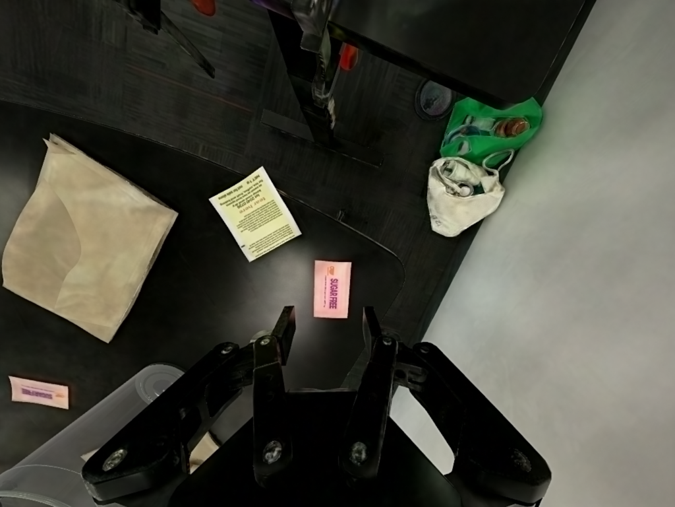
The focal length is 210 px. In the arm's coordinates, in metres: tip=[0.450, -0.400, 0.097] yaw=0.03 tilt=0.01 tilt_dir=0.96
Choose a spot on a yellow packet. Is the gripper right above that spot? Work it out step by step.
Yellow packet: at (262, 213)
Where the gripper would land: (330, 290)
Offset right in the image ≈ -0.060 m
Offset up in the image ≈ 0.075 m
Image right, in the arm's axes = (cos(yaw), sin(yaw)) = (cos(0.03), sin(0.03)) = (1.000, 0.030)
Image up, in the arm's axes = (-sin(yaw), cos(yaw)) = (-0.030, 1.000)
Move = offset right · image right + offset up · image up = -0.060 · (1.000, 0.030) + 0.075 · (-0.030, 1.000) = (-0.062, 0.073) m
Goal = tip + move = (0.450, -0.400) + (-0.062, 0.073) = (0.388, -0.327) m
Length of the move = √((-0.062)² + 0.073²) = 0.096 m
Lined up (within 0.02 m)? 0.096 ≥ 0.02, so no
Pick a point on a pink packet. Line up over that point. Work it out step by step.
Pink packet: at (328, 275)
Where the gripper would land: (330, 290)
Offset right in the image ≈ -0.002 m
Offset up in the image ≈ 0.015 m
Image right, in the arm's axes = (cos(yaw), sin(yaw)) = (cos(0.03), sin(0.03)) = (1.000, 0.030)
Image up, in the arm's axes = (-sin(yaw), cos(yaw)) = (-0.030, 1.000)
Move = offset right · image right + offset up · image up = -0.002 · (1.000, 0.030) + 0.015 · (-0.030, 1.000) = (-0.002, 0.015) m
Goal = tip + move = (0.450, -0.400) + (-0.002, 0.015) = (0.448, -0.385) m
Length of the move = √((-0.002)² + 0.015²) = 0.015 m
Lined up already (within 0.02 m)? 0.015 < 0.02, so yes
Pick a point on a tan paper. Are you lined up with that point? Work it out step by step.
Tan paper: at (34, 265)
Where the gripper would land: (330, 290)
Offset right in the image ≈ -0.275 m
Offset up in the image ≈ 0.028 m
Image right, in the arm's axes = (cos(yaw), sin(yaw)) = (cos(0.03), sin(0.03)) = (1.000, 0.030)
Image up, in the arm's axes = (-sin(yaw), cos(yaw)) = (-0.030, 1.000)
Move = offset right · image right + offset up · image up = -0.275 · (1.000, 0.030) + 0.028 · (-0.030, 1.000) = (-0.276, 0.020) m
Goal = tip + move = (0.450, -0.400) + (-0.276, 0.020) = (0.174, -0.380) m
Length of the move = √((-0.276)² + 0.020²) = 0.277 m
Lined up (within 0.02 m)? 0.277 ≥ 0.02, so no
